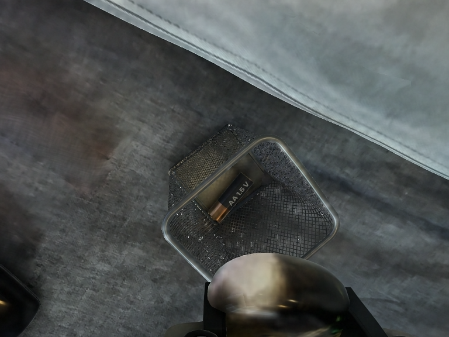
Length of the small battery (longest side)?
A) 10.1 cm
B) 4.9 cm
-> B) 4.9 cm
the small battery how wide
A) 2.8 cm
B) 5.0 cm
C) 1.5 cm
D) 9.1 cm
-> C) 1.5 cm
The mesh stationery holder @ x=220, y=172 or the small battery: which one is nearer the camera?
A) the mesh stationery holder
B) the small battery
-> A) the mesh stationery holder
